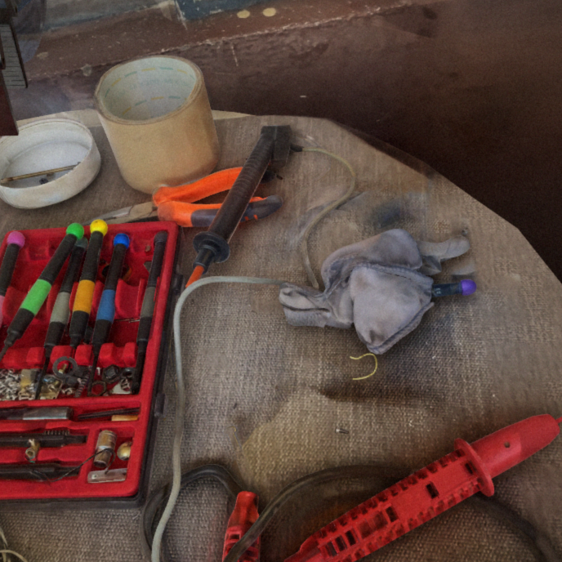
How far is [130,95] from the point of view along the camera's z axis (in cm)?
55.5

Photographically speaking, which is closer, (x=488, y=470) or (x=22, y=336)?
(x=488, y=470)

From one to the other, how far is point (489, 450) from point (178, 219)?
11.27 inches

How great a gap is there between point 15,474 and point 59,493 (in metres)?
0.032

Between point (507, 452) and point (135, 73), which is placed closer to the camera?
point (507, 452)

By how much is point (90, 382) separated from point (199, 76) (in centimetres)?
25.3

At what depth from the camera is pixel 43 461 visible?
0.395 m

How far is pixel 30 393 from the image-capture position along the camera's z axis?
1.404ft

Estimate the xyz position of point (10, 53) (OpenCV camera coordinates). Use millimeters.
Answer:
(-206, -173, 503)

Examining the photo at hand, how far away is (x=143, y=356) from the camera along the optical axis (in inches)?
17.07

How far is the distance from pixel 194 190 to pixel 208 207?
0.025m

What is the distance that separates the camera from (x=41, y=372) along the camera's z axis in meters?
0.438

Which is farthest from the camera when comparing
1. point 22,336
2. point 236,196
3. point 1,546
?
point 236,196

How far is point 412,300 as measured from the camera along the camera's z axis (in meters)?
0.431

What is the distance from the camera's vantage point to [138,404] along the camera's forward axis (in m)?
0.414

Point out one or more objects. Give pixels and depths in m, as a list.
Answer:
- black test probe [267,144]: 0.537 m
- beige hollow cylinder [143,95]: 0.562 m
- dark grey cable [407,470]: 0.373 m
- red test probe [487,451]: 0.353 m
- purple-capped screwdriver [439,291]: 0.448 m
- yellow-capped screwdriver [84,311]: 0.456 m

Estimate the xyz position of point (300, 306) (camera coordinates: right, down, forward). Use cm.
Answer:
(1.3, 1.7, 43.5)

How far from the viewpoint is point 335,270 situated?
1.438ft
